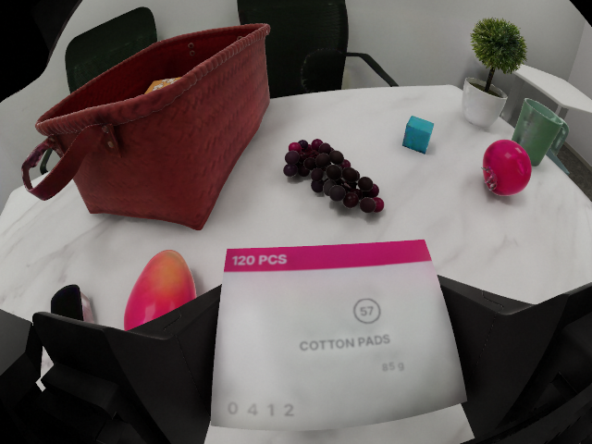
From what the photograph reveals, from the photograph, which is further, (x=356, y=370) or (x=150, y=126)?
(x=150, y=126)

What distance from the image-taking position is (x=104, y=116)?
18.0 cm

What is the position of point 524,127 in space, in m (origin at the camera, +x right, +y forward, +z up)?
(0.416, 0.335, 0.173)

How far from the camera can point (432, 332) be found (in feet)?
0.237

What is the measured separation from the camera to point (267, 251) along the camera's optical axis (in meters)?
0.096

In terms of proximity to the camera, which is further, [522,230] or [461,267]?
[522,230]

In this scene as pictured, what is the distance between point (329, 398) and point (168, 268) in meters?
0.189

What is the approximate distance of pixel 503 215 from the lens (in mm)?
291

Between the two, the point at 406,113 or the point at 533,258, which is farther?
the point at 406,113

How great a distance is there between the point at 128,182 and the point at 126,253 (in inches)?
3.47

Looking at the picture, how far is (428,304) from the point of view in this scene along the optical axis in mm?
79

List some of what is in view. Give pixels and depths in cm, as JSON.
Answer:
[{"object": "pink round fruit", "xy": [501, 173], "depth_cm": 27.9}, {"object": "blue cube", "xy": [419, 140], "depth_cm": 36.7}, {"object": "green mug", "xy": [542, 120], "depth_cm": 29.1}, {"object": "white paper box", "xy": [369, 363], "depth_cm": 6.8}, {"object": "red storage basket", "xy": [220, 112], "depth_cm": 29.3}, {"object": "potted plant", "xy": [499, 37], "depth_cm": 29.1}]

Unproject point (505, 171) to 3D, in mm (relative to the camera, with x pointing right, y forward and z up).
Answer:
(281, 274, 68)

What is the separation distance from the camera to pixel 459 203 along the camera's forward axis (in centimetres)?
30.9

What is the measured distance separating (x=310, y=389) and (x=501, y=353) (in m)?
0.055

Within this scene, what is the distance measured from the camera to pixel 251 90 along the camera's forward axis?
37.2cm

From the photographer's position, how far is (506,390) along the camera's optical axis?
4.5 centimetres

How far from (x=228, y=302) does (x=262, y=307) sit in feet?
0.037
